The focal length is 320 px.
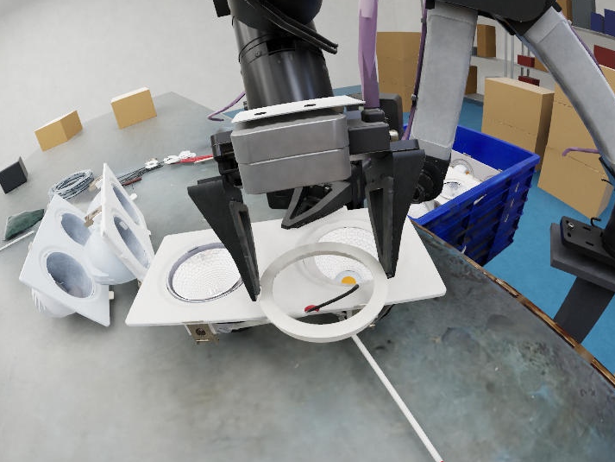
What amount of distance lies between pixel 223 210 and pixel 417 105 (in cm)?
28.4

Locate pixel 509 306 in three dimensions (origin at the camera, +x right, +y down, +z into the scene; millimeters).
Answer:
(246, 86, 325)

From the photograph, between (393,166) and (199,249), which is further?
(199,249)

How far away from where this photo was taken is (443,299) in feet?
1.15

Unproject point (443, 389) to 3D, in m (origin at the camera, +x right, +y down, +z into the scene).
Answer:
(0.134, 0.146, 0.258)

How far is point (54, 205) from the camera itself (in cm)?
41.1

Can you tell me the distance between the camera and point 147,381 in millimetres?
282

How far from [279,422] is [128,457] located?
0.495ft

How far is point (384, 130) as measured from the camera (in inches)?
4.59

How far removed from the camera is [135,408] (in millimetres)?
253

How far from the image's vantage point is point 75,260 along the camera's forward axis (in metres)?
0.37

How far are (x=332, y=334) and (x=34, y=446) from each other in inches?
13.89

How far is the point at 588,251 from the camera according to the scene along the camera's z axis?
1.027 feet

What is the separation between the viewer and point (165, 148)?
37.60 inches

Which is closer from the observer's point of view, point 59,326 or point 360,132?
point 360,132

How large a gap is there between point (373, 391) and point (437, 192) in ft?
0.80

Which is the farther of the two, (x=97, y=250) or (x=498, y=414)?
(x=97, y=250)
